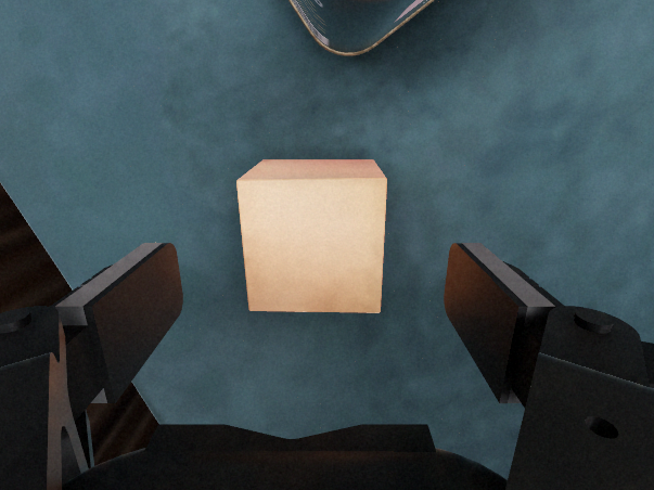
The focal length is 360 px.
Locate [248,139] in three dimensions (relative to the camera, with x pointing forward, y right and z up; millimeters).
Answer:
(163, -35, 48)

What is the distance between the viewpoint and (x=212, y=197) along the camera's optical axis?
0.173 metres

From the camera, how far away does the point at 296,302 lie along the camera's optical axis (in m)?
0.136

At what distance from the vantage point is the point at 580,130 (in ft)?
0.531

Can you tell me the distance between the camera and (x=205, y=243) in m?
0.181

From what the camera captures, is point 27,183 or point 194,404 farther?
point 194,404

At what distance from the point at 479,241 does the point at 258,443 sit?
16.5 centimetres

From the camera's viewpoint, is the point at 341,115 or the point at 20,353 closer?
the point at 20,353

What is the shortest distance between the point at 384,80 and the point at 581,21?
82 mm

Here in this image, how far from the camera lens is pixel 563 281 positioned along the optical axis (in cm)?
18.7

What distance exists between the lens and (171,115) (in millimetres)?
160

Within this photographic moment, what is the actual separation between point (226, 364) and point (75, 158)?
5.07 inches

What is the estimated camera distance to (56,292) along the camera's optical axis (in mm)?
301

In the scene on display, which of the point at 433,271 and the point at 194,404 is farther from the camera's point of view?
the point at 194,404

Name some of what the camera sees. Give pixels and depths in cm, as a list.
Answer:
- cube (315, 239): 12.7 cm

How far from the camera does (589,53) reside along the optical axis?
15.1 centimetres

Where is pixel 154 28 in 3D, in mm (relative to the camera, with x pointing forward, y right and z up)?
(148, -71, 89)

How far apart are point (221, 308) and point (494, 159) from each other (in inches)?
6.05
